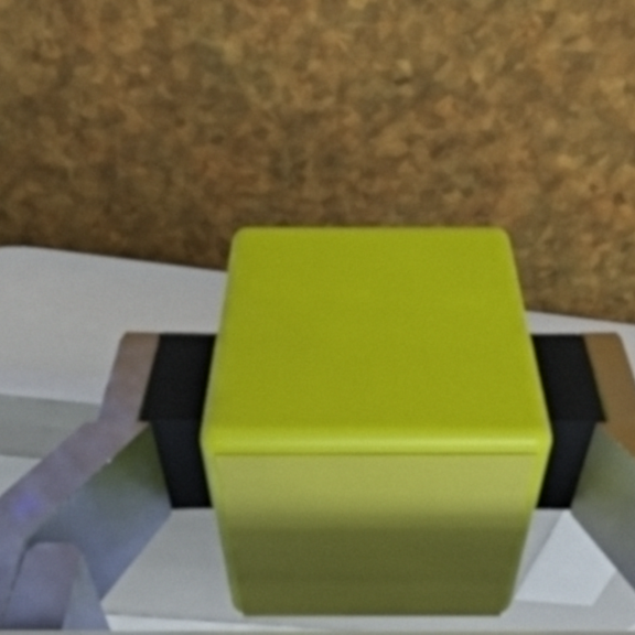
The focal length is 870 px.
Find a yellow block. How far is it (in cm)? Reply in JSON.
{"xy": [388, 505], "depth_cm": 9.3}
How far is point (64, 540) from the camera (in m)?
0.09
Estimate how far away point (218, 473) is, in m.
0.09
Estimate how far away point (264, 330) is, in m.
0.10
